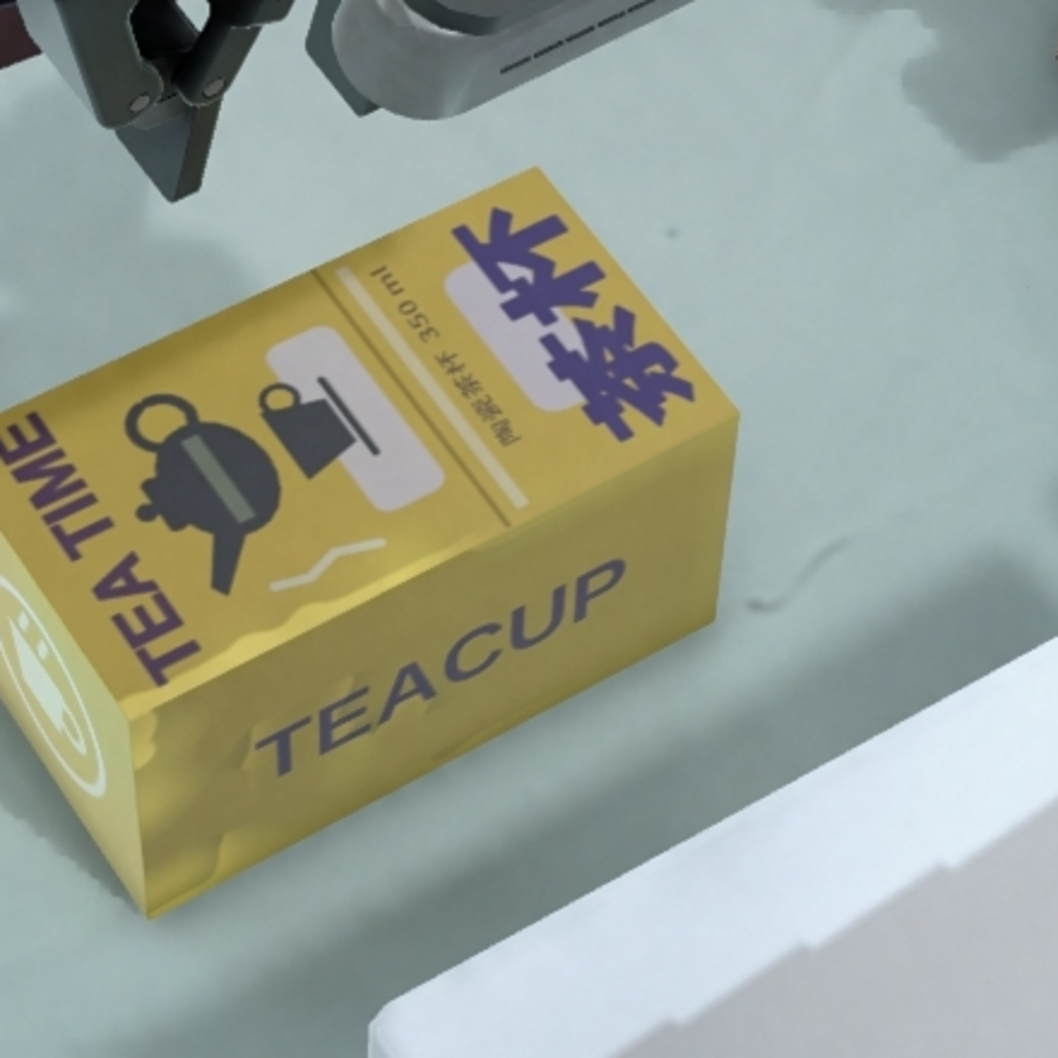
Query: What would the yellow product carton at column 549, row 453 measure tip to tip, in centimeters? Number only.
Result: 18.0
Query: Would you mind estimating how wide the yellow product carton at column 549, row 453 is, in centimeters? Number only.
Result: 12.2
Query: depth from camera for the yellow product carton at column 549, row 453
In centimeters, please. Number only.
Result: 88.2
